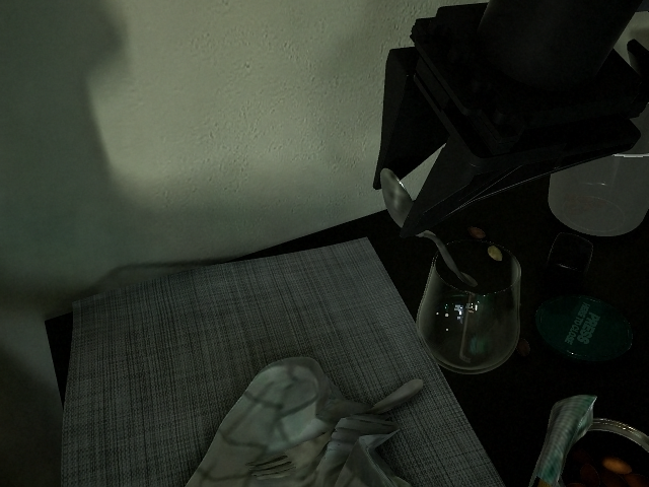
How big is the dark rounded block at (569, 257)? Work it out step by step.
Real span ≈ 6.2 cm
Endpoints: (558, 293), (577, 235)
Apparent span = √((577 - 558)² + (293 - 235)²) = 61 px
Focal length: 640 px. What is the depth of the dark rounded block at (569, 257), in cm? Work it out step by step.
Distance = focal length · real span / apparent span = 640 · 6.2 / 61 = 65.0 cm
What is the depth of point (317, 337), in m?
0.618
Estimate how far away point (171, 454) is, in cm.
52.3
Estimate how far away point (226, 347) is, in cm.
61.2
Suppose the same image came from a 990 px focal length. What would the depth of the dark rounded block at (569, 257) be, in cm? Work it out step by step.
Distance = focal length · real span / apparent span = 990 · 6.2 / 61 = 100.6 cm
